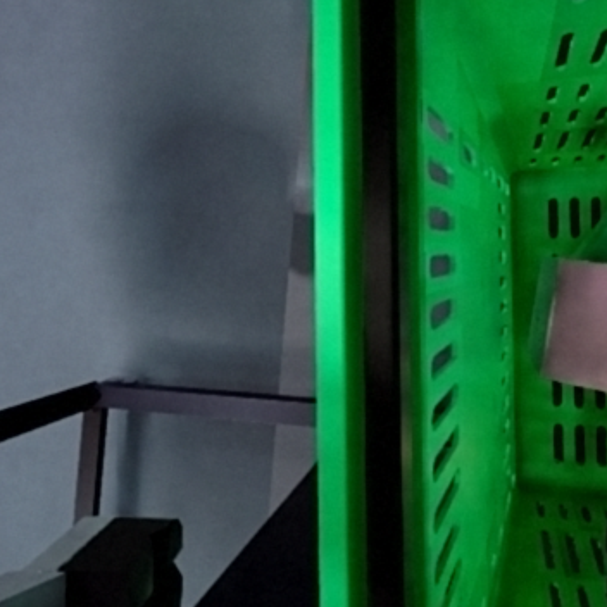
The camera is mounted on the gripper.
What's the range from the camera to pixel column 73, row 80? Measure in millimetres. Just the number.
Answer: 1242
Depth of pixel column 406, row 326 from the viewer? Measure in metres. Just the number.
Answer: 0.111
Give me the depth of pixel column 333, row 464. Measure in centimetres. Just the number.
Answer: 10.8
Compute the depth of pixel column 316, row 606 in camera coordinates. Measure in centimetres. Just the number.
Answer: 60.7
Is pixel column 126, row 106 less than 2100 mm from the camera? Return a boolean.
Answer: true
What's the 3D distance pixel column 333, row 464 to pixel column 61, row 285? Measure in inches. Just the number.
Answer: 51.9
